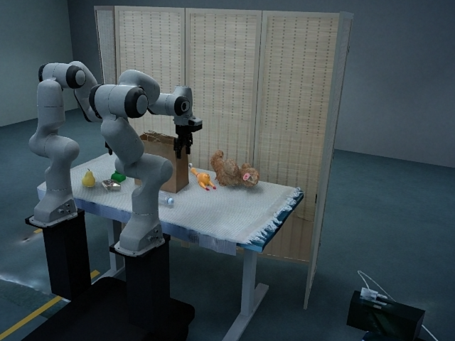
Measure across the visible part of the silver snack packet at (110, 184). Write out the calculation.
Actual size ≈ 9.3 cm
Opposite edges: (103, 185), (120, 183)
Size in pixels = √((120 − 103)² + (185 − 183)²) = 17 px
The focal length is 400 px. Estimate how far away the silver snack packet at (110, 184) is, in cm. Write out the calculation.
Depth = focal length × actual size / size in pixels = 400 × 9.3 / 17 = 218.8 cm
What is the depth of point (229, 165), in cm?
228.1
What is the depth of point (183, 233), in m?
1.90
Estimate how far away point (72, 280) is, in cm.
200.6
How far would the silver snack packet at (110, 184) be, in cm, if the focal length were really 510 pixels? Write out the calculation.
Depth = focal length × actual size / size in pixels = 510 × 9.3 / 17 = 279.0 cm
